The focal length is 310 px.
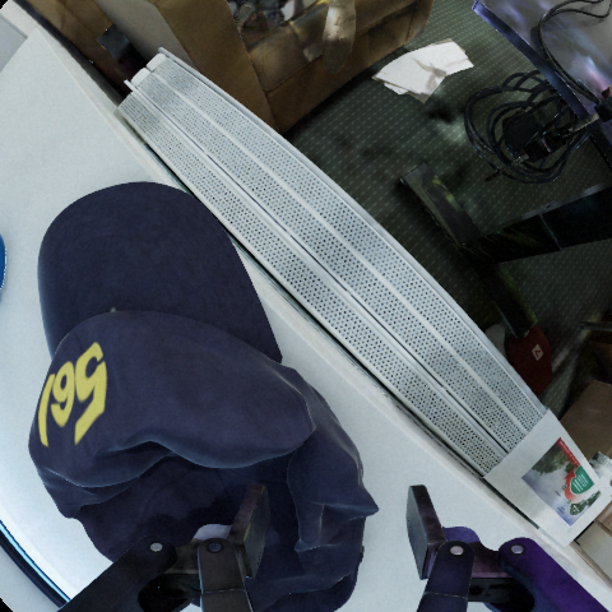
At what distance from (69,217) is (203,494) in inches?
6.87

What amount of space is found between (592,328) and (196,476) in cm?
50.0

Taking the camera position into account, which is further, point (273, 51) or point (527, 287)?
point (527, 287)

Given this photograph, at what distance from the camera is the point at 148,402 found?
8.3 cm

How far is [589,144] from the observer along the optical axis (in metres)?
0.782

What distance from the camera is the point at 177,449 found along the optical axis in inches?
3.36

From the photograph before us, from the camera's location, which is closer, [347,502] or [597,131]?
[347,502]

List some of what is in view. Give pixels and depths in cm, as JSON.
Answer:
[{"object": "paper", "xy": [418, 80], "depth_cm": 86.6}]

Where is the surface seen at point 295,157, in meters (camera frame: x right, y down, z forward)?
(-0.015, -0.163, 0.318)

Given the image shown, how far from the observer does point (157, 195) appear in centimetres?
14.4

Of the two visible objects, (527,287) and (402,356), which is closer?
(402,356)

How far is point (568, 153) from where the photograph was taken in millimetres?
254

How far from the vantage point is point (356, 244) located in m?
0.314

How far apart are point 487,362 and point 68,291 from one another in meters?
0.370

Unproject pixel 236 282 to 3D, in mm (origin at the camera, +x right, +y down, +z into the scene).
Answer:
(-34, -11, 148)

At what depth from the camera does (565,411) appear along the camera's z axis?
2.743 feet

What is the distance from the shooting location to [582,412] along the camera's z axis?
75.3cm

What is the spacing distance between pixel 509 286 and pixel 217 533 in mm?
962
